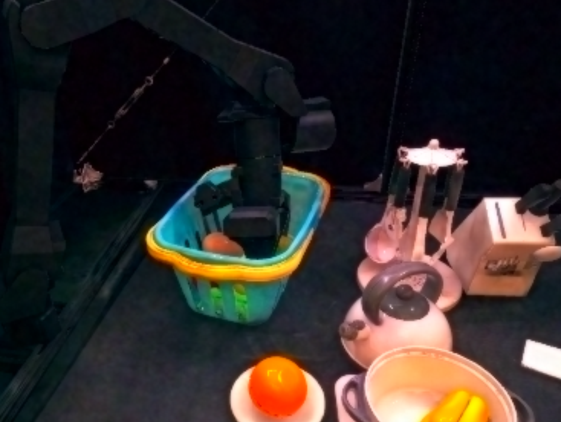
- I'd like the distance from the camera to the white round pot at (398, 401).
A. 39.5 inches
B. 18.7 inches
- B.
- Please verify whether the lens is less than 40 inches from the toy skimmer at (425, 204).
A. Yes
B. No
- A.
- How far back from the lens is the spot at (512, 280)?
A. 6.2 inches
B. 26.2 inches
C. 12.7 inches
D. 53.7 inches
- B.
